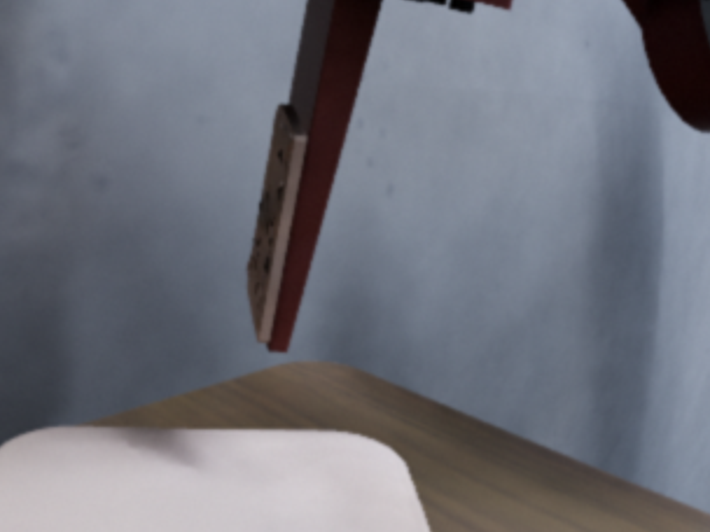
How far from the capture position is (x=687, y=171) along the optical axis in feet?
2.28

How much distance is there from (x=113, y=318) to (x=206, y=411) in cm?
5.4

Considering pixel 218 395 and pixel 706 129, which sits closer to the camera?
pixel 706 129

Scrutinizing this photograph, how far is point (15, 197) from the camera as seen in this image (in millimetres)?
235

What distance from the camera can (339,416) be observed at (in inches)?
11.46

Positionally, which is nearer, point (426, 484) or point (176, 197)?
point (426, 484)

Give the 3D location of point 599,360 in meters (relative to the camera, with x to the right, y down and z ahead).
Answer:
(0.218, 0.082, 0.619)

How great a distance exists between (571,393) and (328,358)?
304 millimetres

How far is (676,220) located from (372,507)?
64.9 cm

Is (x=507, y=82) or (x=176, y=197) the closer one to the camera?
(x=176, y=197)

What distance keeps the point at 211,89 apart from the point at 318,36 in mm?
182

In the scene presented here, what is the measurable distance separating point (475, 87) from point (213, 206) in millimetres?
186

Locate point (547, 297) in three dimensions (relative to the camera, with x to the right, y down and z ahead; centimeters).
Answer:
(14.2, 2.2, 52.1)

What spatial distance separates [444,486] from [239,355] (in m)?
0.12

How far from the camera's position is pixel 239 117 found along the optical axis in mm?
297

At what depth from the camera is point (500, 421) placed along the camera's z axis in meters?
0.51

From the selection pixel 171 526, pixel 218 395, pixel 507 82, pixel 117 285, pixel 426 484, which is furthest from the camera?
pixel 507 82

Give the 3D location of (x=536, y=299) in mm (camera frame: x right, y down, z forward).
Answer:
(130, 23, 508)

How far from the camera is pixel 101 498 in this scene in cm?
13.2

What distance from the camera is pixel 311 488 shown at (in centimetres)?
14.2

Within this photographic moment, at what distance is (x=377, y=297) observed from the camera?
0.38 meters

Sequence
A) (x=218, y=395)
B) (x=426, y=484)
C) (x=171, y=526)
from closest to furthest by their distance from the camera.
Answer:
(x=171, y=526) → (x=426, y=484) → (x=218, y=395)

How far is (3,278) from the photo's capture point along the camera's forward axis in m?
0.24
